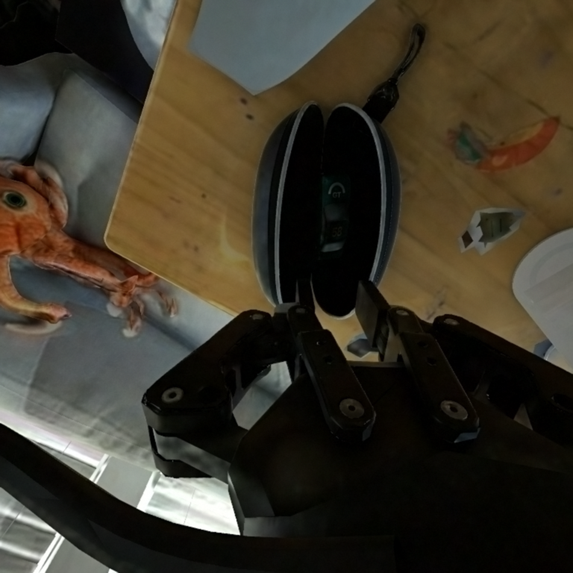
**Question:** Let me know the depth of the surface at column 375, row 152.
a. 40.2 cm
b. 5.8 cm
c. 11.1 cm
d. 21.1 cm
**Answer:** d. 21.1 cm

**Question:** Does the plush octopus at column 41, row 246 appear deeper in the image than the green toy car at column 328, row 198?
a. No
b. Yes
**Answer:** b. Yes

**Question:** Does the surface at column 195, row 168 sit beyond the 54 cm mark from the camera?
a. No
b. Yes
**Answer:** a. No

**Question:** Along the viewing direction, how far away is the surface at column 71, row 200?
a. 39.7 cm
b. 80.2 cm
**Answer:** b. 80.2 cm

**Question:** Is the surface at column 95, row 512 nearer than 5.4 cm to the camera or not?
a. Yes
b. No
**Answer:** a. Yes

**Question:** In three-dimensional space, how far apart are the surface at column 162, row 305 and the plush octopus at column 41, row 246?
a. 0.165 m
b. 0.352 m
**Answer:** b. 0.352 m

